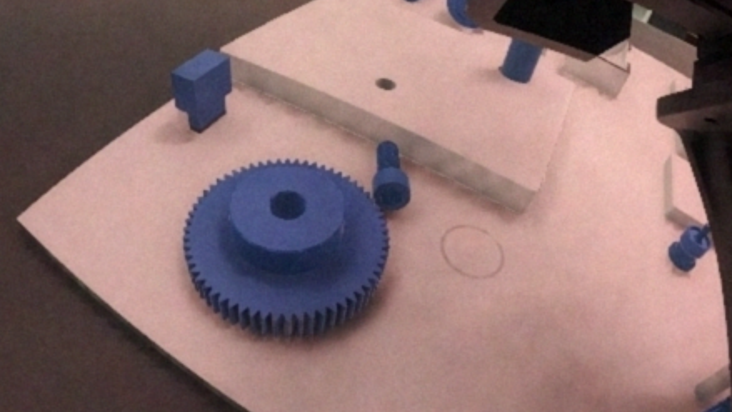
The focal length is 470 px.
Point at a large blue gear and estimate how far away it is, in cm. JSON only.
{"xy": [274, 262], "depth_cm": 12.2}
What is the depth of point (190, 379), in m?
0.119
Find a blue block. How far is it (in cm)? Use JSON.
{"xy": [195, 94], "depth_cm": 15.5}
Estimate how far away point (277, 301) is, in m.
0.121
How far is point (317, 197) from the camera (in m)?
0.133
